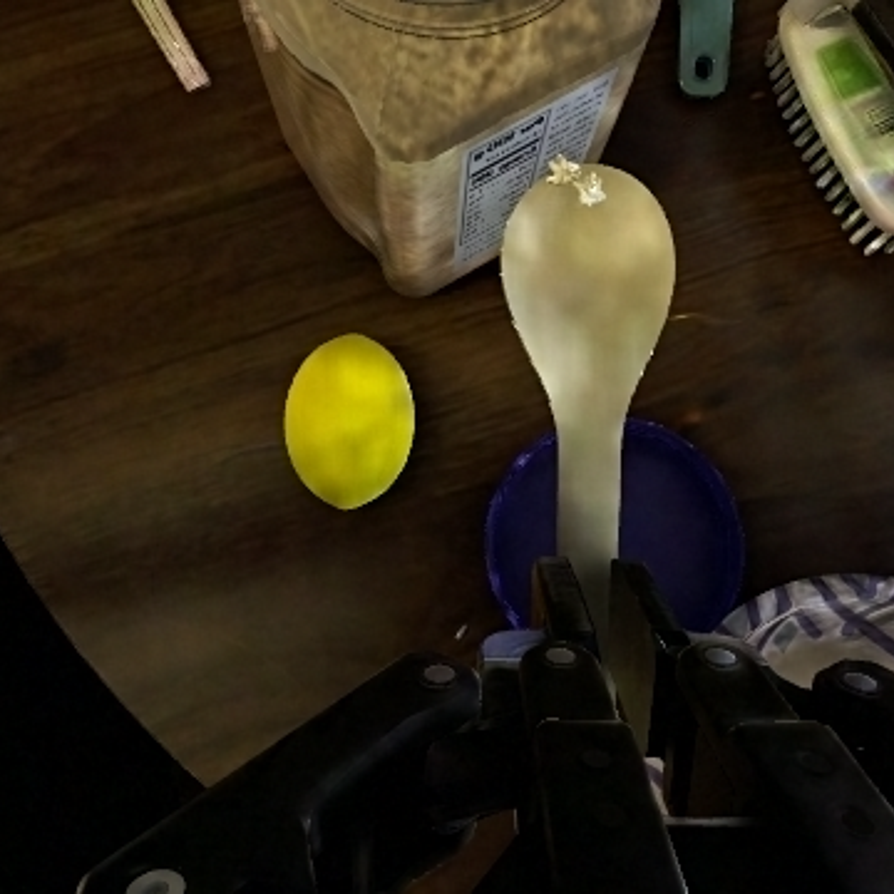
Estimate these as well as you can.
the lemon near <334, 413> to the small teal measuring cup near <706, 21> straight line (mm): 226
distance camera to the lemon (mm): 271
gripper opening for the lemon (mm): 44
